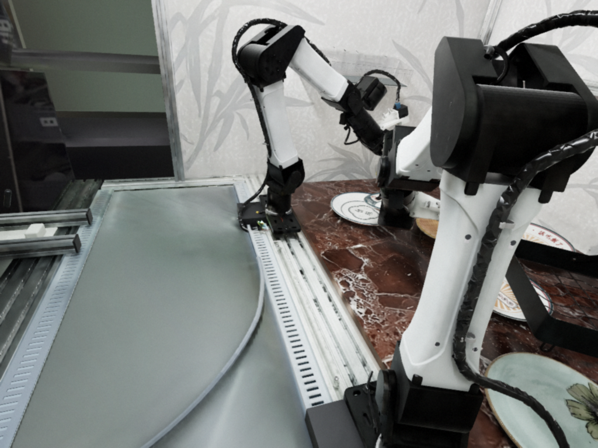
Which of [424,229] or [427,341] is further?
[424,229]

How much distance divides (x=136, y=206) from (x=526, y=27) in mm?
909

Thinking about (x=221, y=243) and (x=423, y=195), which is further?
(x=221, y=243)

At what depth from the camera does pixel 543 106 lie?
21.7cm

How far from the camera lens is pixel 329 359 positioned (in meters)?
0.524

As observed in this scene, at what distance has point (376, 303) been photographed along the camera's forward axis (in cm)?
64.2

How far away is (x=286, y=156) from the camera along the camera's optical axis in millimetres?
767

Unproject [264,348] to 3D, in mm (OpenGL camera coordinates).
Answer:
(-56, -206, -540)

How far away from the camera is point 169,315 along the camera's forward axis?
58.5cm

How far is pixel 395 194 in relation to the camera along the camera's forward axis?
0.533 m

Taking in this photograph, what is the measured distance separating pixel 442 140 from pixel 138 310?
1.862 feet

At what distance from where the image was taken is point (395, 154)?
46.6 cm

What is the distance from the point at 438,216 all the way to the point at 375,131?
0.359m

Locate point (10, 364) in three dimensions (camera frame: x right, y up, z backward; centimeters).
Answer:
(-41.8, -20.4, -47.4)

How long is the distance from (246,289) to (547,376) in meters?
0.528

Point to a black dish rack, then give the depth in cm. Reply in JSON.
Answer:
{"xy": [537, 254], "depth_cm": 75.4}

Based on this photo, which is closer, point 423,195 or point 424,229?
point 423,195

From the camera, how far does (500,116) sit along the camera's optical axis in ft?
0.713
